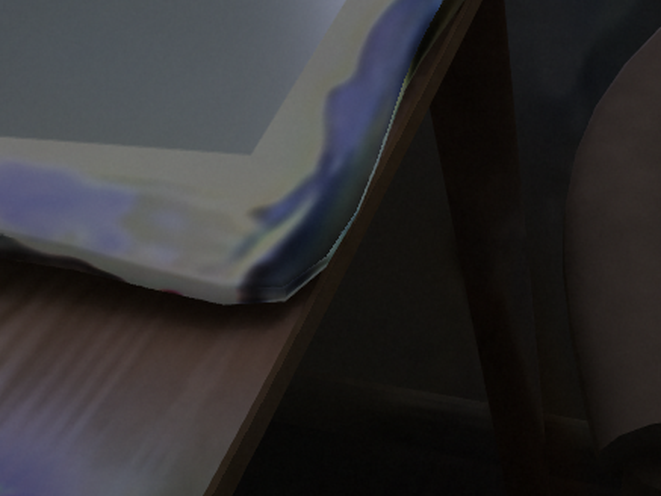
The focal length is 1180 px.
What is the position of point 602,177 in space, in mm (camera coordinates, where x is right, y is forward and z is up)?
(95, 407, 25)

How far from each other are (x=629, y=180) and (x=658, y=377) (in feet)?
0.278

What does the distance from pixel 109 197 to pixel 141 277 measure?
0.033 metres

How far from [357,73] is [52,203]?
10.6cm

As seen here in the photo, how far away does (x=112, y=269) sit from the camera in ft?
1.029

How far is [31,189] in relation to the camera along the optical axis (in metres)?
0.333

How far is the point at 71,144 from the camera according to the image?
35.0 centimetres

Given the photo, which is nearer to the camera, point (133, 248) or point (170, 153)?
point (133, 248)

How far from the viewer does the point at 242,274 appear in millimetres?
305

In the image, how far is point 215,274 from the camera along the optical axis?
30.6cm

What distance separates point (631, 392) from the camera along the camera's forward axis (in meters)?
0.343

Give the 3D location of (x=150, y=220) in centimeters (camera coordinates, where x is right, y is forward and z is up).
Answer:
(-4.9, 32.4, 0.8)

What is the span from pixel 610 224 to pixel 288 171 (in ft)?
0.378

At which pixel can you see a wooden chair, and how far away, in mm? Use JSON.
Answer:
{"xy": [649, 195], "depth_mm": 397}

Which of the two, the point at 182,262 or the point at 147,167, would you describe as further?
the point at 147,167

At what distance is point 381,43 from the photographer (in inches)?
14.97

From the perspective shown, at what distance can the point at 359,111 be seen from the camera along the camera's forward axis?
1.199 ft
